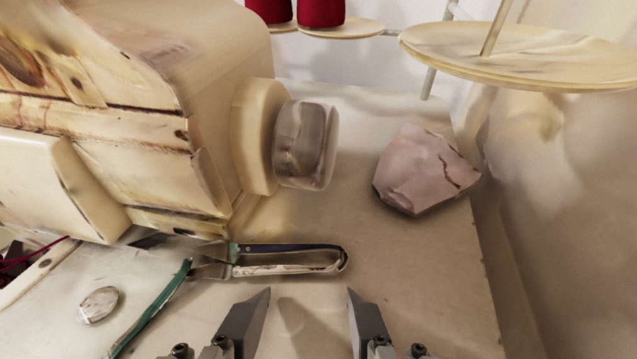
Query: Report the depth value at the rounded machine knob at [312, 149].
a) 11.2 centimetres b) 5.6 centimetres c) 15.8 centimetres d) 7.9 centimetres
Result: c) 15.8 centimetres
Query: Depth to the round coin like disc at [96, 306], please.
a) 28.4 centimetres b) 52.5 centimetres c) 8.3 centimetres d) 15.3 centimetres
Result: d) 15.3 centimetres
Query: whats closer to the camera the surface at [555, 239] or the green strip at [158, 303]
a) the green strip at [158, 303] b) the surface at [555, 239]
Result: a) the green strip at [158, 303]
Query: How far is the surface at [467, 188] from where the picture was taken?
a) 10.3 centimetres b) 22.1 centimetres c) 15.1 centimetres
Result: b) 22.1 centimetres
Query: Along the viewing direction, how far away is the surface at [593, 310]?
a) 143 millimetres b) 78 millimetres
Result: a) 143 millimetres
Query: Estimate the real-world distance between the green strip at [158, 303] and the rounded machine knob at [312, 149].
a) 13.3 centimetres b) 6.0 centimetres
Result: a) 13.3 centimetres
